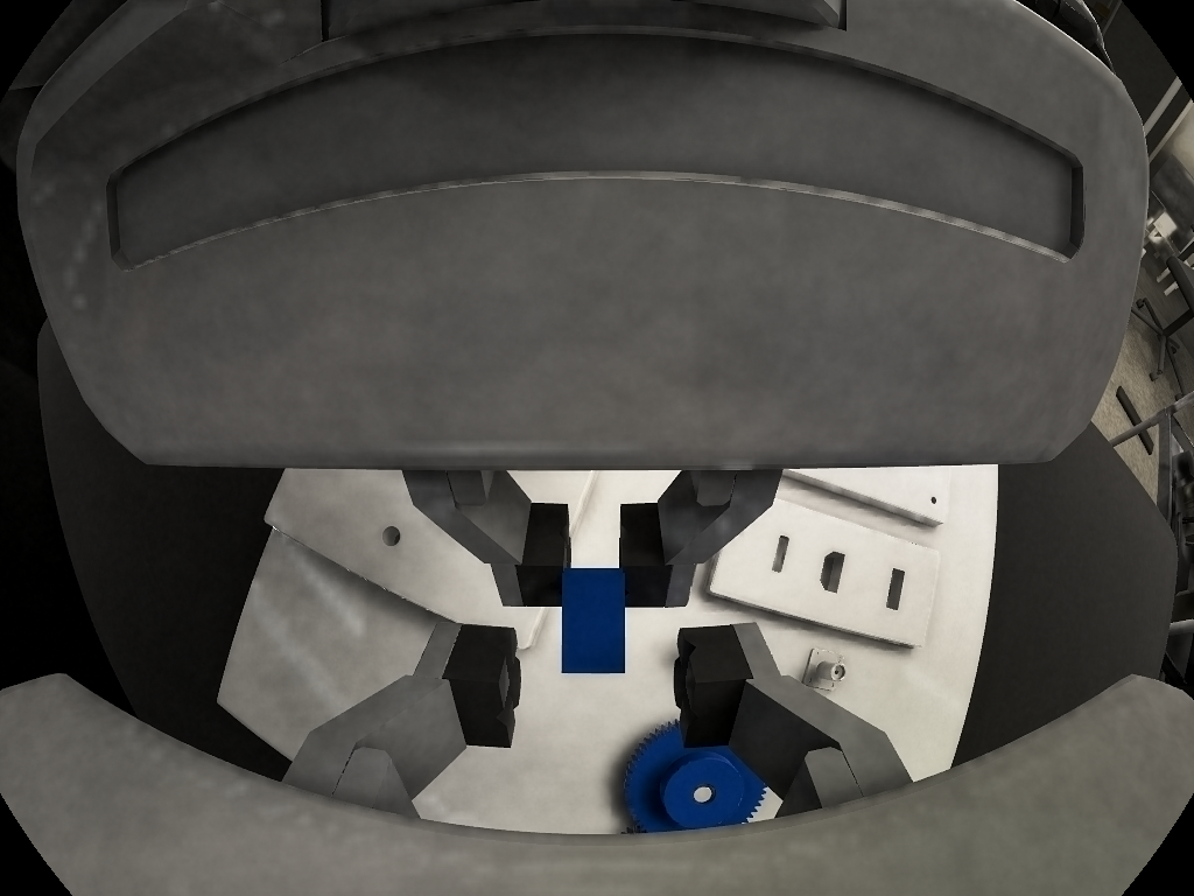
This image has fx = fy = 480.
In reality, the blue rectangular block is 1.2 cm wide.
From where the picture was taken, the blue rectangular block is about 8.5 cm away.
